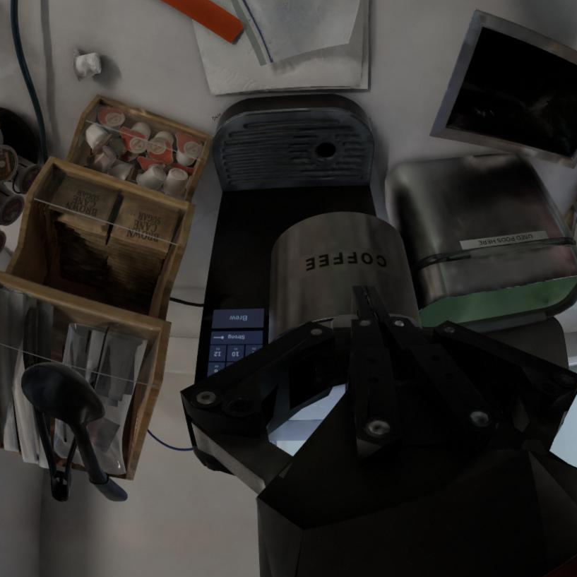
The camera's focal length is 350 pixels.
Query: Report the depth value at pixel (x=376, y=415). [cm]
Result: About 7.7 cm
Query: Which is the far one, the wooden organizer at pixel (x=121, y=338) or the drip plate at pixel (x=329, y=134)?
Result: The drip plate
Query: Can you measure the wooden organizer at pixel (x=121, y=338) to the drip plate at pixel (x=329, y=134), in cm?
Result: About 30.6 cm
Query: What's nearer the camera in this picture, pixel (x=362, y=169) or pixel (x=409, y=340)?
Result: Pixel (x=409, y=340)
Query: Which one is more distant from the lens: the cable at pixel (x=18, y=48) or pixel (x=185, y=563)?
Result: Pixel (x=185, y=563)
